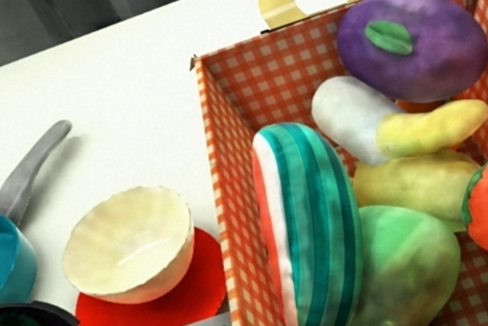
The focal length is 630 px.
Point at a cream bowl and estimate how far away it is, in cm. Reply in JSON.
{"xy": [130, 259], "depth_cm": 40.5}
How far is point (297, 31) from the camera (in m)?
0.370
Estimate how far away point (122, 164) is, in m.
0.482
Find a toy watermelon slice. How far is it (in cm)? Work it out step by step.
Location: (290, 180)
Edges: (265, 247), (361, 227)
Apparent size = sqrt((361 - 265)**2 + (247 - 227)**2) = 98 px
Actual size ~ 4.6 cm
Distance = focal length * actual size / apparent size = 630 * 4.6 / 98 = 29.6 cm
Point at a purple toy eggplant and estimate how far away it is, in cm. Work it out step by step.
Location: (408, 68)
Edges: (337, 46), (487, 46)
Apparent size = 487 - 337 = 150 px
Actual size ~ 8.0 cm
Distance = focal length * actual size / apparent size = 630 * 8.0 / 150 = 33.6 cm
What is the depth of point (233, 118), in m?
0.379
